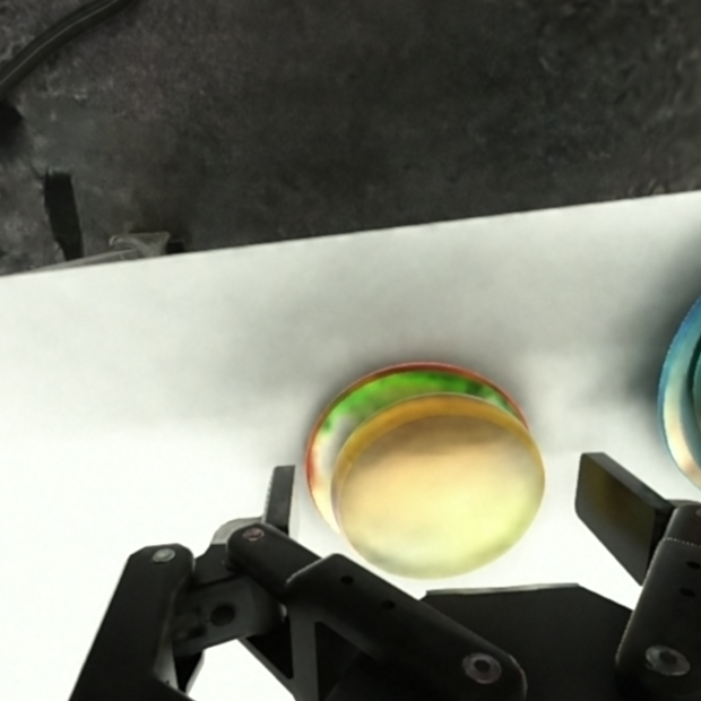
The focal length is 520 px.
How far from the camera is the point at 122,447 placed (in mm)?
168

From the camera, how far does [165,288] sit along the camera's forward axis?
15.6cm

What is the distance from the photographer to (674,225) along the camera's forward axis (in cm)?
15.9

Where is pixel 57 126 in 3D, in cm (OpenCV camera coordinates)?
(-46.8, -34.1, 86.2)

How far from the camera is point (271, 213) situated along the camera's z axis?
91.5 cm

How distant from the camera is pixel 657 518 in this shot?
12.1 cm

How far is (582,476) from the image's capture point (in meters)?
0.15

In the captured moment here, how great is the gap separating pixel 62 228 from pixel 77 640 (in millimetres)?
866

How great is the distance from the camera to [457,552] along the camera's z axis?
0.15 metres

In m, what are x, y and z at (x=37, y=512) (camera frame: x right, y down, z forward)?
(-0.109, 0.059, 0.173)

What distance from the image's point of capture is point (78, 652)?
0.625ft

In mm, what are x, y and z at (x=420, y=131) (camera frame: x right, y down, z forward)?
(110, -340, 895)

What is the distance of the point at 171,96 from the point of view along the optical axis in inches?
33.90

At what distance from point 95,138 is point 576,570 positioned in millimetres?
936
